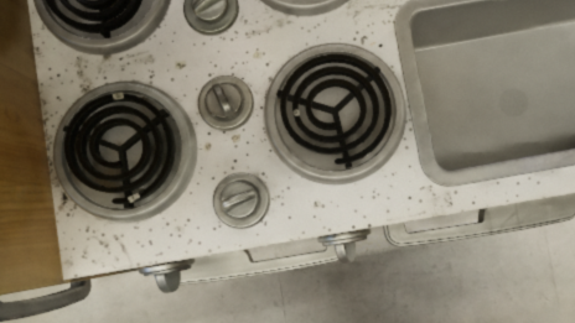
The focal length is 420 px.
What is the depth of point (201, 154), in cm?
40.7
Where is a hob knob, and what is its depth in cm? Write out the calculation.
Pixel: (215, 0)
Edges: (192, 3), (227, 3)
Size in pixels = 227 - 192 = 35 px
True size: about 3.2 cm
Distance from the camera = focal length * true size / size in pixels = 420 * 3.2 / 35 = 38.4 cm
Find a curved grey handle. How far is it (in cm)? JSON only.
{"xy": [15, 310], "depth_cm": 39.2}
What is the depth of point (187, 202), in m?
0.404
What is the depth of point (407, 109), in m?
0.406
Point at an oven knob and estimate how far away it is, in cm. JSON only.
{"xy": [343, 250], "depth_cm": 43.1}
